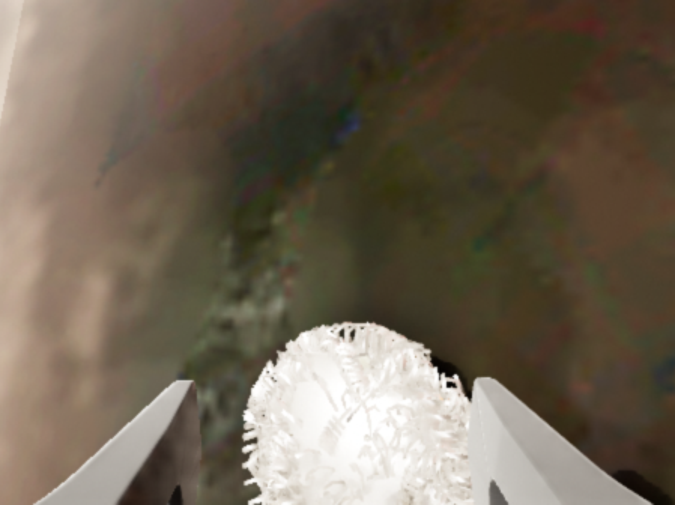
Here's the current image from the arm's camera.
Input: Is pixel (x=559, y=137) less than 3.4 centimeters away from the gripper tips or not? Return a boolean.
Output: false
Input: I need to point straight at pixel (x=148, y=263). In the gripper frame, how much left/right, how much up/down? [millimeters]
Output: 53 millimeters left / 31 millimeters down
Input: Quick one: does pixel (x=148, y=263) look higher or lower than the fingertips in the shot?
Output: higher
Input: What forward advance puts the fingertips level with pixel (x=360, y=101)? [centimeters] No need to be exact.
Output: 9 centimeters
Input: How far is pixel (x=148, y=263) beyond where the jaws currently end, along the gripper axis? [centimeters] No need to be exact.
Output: 10 centimeters
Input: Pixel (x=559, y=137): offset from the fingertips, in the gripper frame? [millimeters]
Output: 47 millimeters right / 23 millimeters up / 53 millimeters forward
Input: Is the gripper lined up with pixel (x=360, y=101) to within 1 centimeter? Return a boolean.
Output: false
